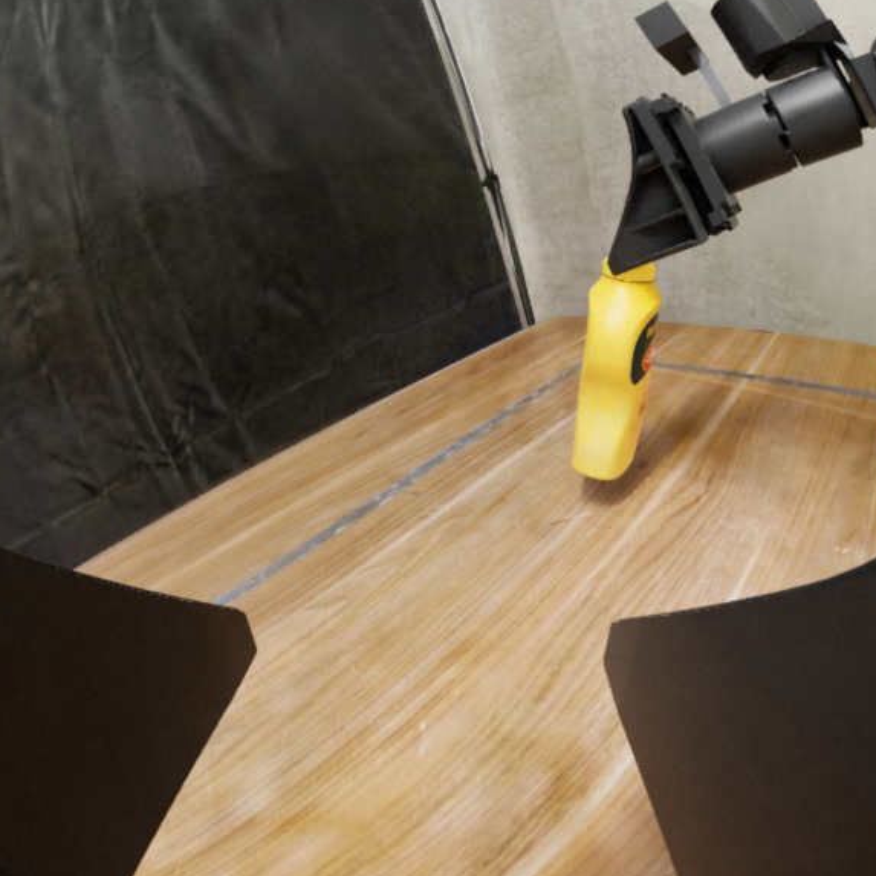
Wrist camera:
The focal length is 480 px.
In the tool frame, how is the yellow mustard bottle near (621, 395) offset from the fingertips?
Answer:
The TCP reaches the yellow mustard bottle near (621, 395) after a tool-frame translation of 0.120 metres right, 0.016 metres down and 0.271 metres forward.
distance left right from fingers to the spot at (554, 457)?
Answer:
The lateral move that lines the hand up with the spot at (554, 457) is 0.095 metres right.
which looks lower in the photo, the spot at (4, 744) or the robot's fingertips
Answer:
The spot at (4, 744) is lower in the photo.
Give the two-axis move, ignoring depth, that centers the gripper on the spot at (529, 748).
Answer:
In the plane at right angles to the fingers, the tool must move to align with the spot at (529, 748) by 0.041 metres right and 0.179 metres down.
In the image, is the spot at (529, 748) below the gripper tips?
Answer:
Yes.
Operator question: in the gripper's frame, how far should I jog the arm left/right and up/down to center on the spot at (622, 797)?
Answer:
In the end effector's frame, pointing the fingers straight at the spot at (622, 797) calls for a shift of 0.087 metres right and 0.176 metres down.
